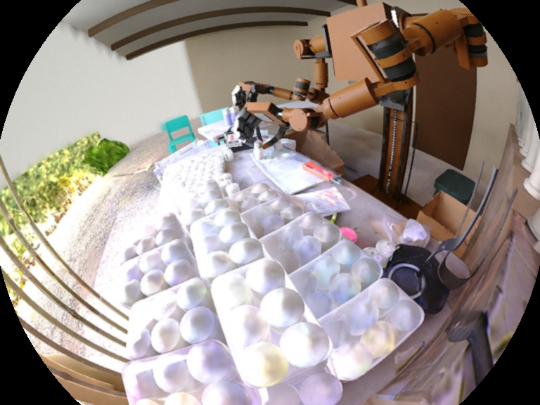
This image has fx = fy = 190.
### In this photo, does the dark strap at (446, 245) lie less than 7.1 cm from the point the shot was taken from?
No

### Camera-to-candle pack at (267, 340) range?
11.3 cm

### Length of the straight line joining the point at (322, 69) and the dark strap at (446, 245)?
105.7 cm

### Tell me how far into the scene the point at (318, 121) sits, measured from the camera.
48.8 cm

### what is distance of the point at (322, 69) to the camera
85.5 cm

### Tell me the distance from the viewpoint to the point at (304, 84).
75.0 cm

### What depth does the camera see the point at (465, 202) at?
70.0 cm

